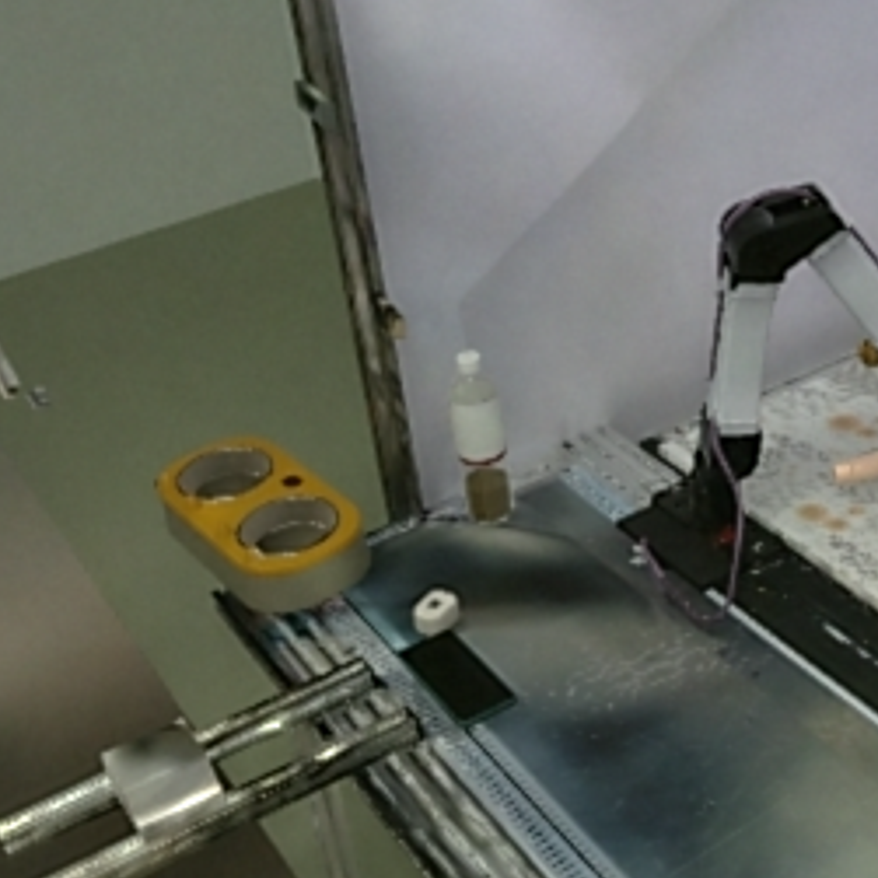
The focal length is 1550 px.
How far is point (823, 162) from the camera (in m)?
2.189
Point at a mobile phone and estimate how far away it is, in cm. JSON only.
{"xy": [442, 659], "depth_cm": 178.0}
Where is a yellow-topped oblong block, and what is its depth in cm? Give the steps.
Location: (302, 557)
Endpoints: (214, 576), (310, 472)
Apparent size = √((310 − 214)² + (576 − 472)²) = 142 px
Physical size ≈ 18.8 cm
Depth = focal length × physical size ÷ apparent size = 1550 × 18.8 ÷ 142 = 205.2 cm
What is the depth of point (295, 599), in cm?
189.7
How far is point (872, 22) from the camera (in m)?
2.123
